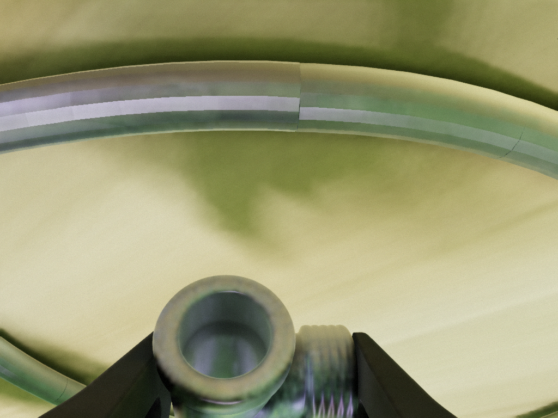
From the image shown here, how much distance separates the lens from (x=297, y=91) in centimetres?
10.5

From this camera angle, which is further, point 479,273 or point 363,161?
point 479,273

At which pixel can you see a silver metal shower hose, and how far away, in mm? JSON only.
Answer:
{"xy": [492, 115], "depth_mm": 111}

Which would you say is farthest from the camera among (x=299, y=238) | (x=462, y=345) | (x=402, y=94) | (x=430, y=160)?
(x=462, y=345)

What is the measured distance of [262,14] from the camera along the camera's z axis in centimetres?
11.6

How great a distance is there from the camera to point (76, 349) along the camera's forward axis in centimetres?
25.4

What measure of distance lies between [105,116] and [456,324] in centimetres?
16.3

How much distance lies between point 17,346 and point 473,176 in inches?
9.06

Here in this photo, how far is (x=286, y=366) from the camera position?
9.2cm

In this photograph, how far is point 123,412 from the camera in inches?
3.09

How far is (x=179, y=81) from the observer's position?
10.5cm

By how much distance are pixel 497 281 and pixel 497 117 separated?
0.303 ft

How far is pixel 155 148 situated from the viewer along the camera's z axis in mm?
150

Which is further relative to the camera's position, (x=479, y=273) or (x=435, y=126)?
(x=479, y=273)

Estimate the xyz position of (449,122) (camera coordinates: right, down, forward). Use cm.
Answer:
(3.7, -1.8, 11.0)

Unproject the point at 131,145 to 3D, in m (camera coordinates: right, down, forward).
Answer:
(-0.043, -0.018, 0.149)

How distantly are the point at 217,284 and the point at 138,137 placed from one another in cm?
6.5

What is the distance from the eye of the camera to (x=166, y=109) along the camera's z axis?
10.5 cm
